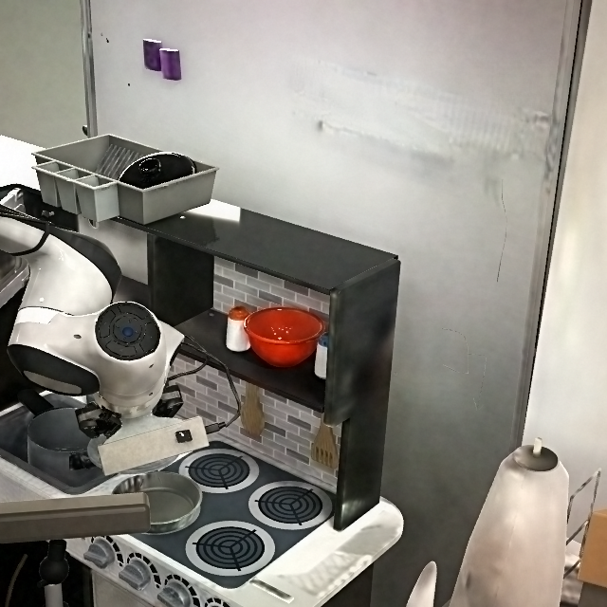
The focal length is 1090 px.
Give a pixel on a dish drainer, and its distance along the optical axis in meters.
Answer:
[90, 177], 1.483 meters

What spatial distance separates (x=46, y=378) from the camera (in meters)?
1.224

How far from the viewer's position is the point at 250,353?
1497 millimetres

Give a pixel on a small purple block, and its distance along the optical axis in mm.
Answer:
(170, 56), 1912 mm

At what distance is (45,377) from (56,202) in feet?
1.217

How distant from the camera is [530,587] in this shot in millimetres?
916

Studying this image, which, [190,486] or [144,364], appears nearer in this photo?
[144,364]

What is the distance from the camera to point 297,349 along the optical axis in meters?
1.426

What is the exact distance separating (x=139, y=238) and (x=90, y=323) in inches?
19.67

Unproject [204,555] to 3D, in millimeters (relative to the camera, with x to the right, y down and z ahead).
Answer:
(-129, 327, 1422)

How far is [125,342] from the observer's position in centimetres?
118.2

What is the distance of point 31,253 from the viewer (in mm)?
1242

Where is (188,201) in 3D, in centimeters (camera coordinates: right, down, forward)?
(-16.0, -14.2, 152.3)

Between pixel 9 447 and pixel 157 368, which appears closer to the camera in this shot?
pixel 157 368

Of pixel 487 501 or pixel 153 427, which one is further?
pixel 153 427

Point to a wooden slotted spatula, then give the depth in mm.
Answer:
(326, 447), 1551 mm

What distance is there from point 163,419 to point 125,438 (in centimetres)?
5.2

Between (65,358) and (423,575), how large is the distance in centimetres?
47.6

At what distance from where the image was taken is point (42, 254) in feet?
4.079

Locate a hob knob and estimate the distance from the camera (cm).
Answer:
[133,574], 146.3 cm

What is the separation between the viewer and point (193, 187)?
1518 millimetres

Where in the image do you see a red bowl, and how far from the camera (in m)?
[289,344], 1.414 m
